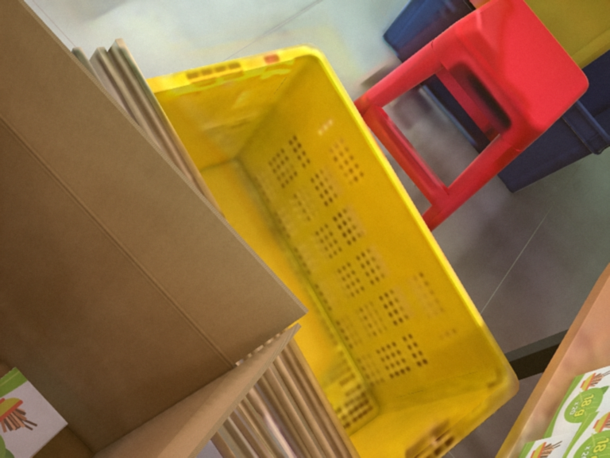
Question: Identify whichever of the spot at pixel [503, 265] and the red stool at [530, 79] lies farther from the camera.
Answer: spot at pixel [503, 265]

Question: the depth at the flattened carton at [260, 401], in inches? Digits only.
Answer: 25.3

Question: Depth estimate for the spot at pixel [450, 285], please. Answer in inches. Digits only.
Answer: 40.1

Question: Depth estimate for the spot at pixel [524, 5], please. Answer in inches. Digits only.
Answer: 54.4

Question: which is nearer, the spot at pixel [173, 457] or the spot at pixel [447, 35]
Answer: spot at pixel [173, 457]

